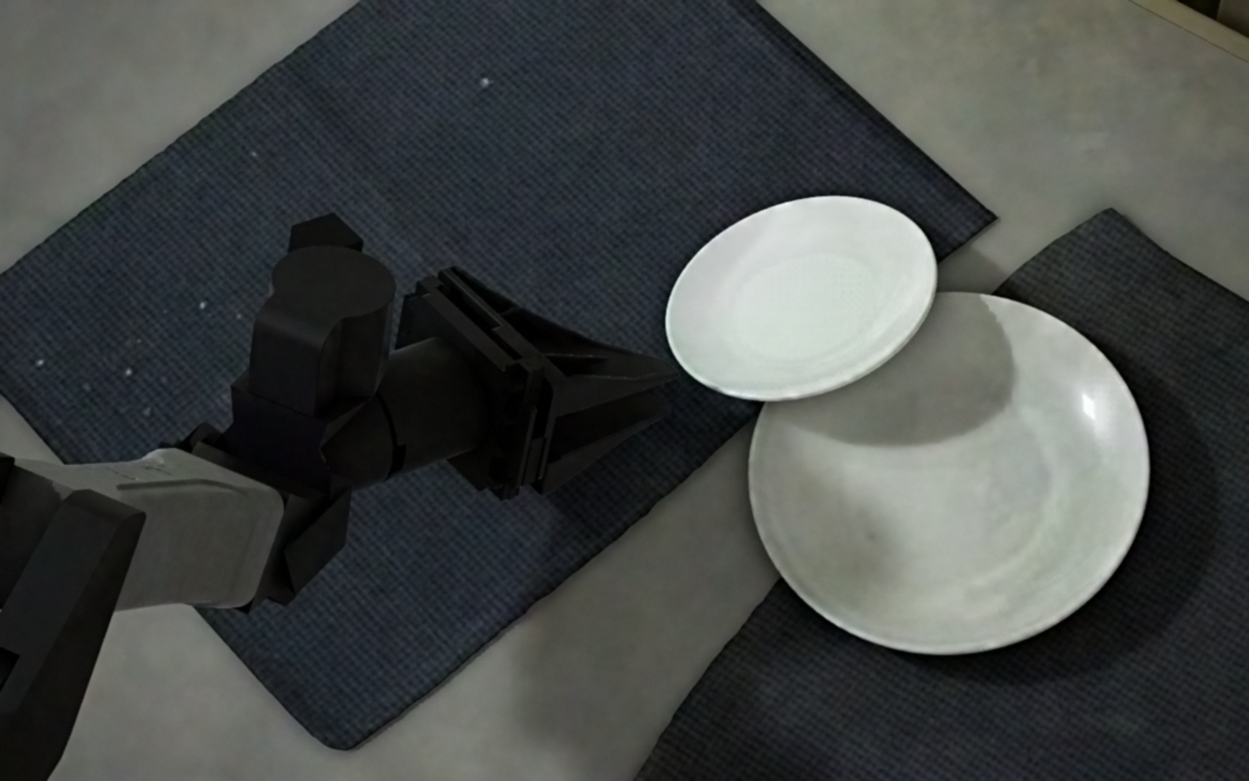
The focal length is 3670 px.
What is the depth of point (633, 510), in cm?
181.9
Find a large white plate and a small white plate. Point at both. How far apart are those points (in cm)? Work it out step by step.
Large white plate: at (1049, 479), depth ≈ 180.0 cm
Small white plate: at (784, 317), depth ≈ 183.8 cm
Difference in the image plane ≈ 15.1 cm
Depth difference = 183.8 − 180.0 = 3.8 cm
Straight-line distance = √(difference in the image plane² + depth difference²) = √(15.1² + 3.8²) = 15.6 cm
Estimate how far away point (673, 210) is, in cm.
189.4
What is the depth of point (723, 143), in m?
1.909
